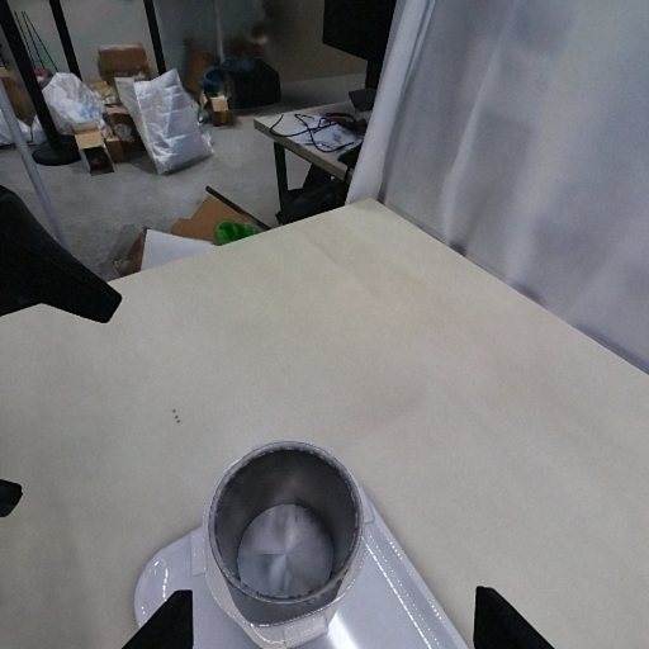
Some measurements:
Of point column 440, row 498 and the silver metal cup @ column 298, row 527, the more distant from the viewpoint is point column 440, row 498.
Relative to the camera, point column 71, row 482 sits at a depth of 35.3 centimetres.
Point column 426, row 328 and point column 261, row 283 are 24.6 centimetres apart.
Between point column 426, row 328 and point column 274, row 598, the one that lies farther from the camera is point column 426, row 328.
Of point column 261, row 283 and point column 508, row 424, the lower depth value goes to point column 508, row 424.
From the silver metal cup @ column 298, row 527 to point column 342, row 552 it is 4.0 centimetres.
